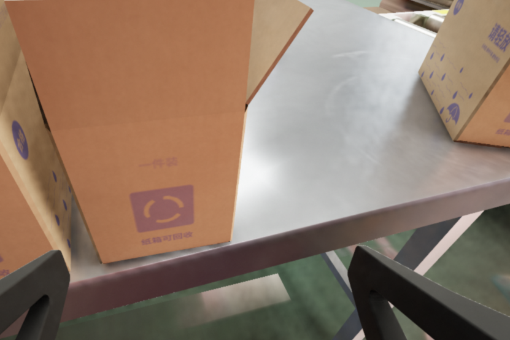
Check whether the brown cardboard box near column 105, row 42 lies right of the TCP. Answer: No
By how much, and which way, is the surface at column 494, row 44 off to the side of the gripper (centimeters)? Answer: Roughly 25.4 cm to the right.
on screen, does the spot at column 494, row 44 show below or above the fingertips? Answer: The spot at column 494, row 44 appears above the fingertips in the image.
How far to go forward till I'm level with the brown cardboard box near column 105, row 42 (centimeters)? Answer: 4.7 cm from the fingertips.
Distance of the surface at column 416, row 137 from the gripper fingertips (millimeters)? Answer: 307 mm in a straight line.
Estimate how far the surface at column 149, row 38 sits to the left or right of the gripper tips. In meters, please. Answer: For the surface at column 149, row 38: 0.021 m to the left.
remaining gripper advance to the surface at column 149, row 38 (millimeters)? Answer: Roughly 50 mm.
